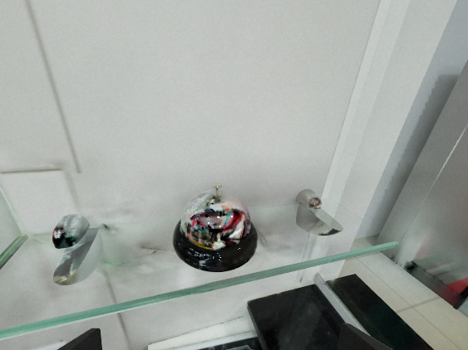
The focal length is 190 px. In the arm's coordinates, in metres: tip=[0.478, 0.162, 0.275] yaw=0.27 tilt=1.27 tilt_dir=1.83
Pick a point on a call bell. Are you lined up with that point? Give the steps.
Call bell: pixel (214, 219)
Where the gripper would land if lowered vertically: below the image
Gap right in the image ≈ -0.005 m
Gap up in the image ≈ 0.098 m
Image right, in the arm's axes = (cos(yaw), sin(yaw)) = (cos(0.27), sin(0.27)) = (0.964, 0.267)
Image up, in the arm's axes = (-sin(yaw), cos(yaw)) = (-0.267, 0.964)
Move = gap right × image right + gap up × image up = -0.005 × (0.964, 0.267) + 0.098 × (-0.267, 0.964) = (-0.031, 0.093) m
Goal = tip + move = (0.478, 0.162) + (-0.031, 0.093) = (0.447, 0.255) m
Distance to move = √((-0.031)² + 0.093²) = 0.098 m
Lined up (within 0.02 m)? 0.098 ≥ 0.02, so no
